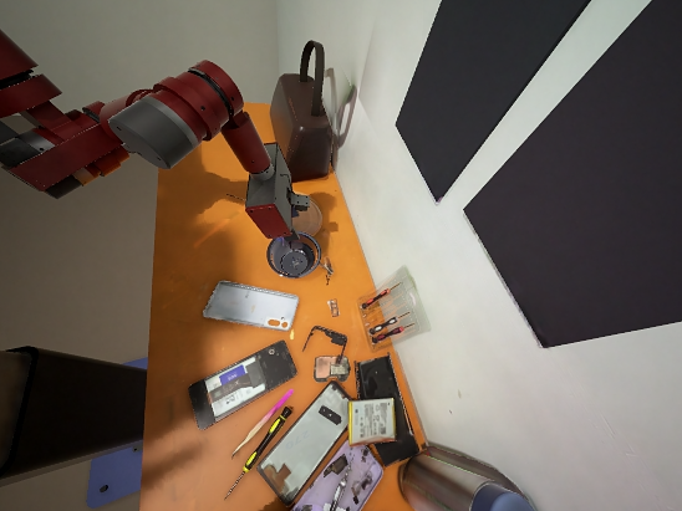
As far as I can tell, the steel bottle near x=448, y=484 is 345 mm from the camera.
The real-world distance between the clear blister pack near x=391, y=320 and the black phone back shell near x=378, y=377 is approximately 132 mm.
The estimated width of the grey phone display panel is 81 mm.
Looking through the camera, the clear blister pack near x=391, y=320 is about 501 mm away.
